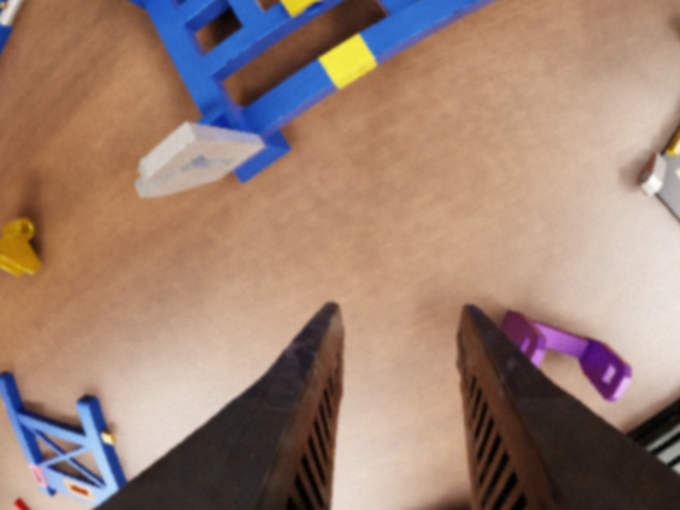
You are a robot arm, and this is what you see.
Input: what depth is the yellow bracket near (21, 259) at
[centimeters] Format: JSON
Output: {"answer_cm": 20.8}
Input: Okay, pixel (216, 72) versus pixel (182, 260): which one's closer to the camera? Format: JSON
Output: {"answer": "pixel (216, 72)"}
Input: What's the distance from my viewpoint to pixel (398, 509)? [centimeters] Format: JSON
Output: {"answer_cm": 22.3}
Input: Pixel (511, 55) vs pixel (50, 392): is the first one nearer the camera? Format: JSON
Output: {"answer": true}
